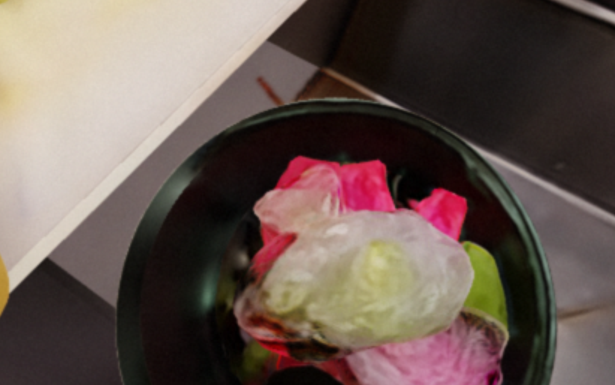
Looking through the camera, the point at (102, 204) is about 37.2 cm away.
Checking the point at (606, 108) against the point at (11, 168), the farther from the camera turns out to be the point at (606, 108).
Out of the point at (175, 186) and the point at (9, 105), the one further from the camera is the point at (175, 186).
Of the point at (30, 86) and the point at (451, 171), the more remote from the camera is the point at (451, 171).
